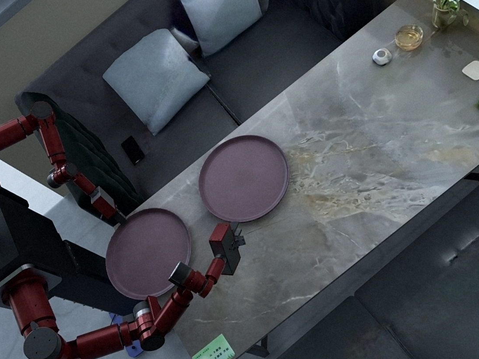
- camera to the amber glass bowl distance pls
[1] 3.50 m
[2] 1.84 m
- 2
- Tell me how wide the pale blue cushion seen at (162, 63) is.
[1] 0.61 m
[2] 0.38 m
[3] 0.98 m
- 2
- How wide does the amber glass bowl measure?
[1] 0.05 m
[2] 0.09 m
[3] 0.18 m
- 2
